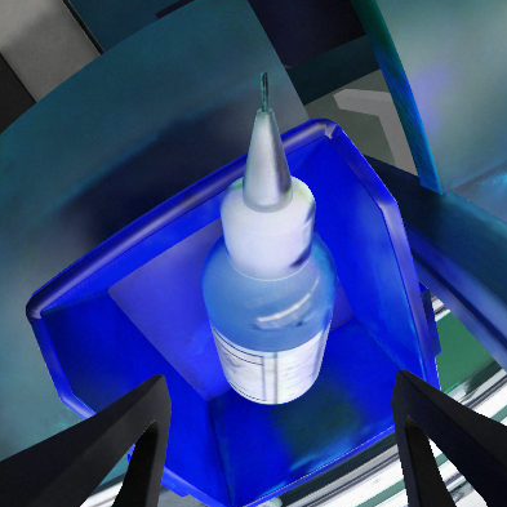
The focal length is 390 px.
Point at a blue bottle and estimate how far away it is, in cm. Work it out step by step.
Location: (289, 336)
Opposite edges: (209, 319), (331, 318)
Size in pixels = √((331 - 209)² + (319 - 318)²) = 122 px
Real size ≈ 4.9 cm
Depth = focal length · real size / size in pixels = 390 · 4.9 / 122 = 15.7 cm
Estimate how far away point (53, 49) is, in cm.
50.1
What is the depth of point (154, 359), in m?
0.215
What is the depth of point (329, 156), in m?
0.142
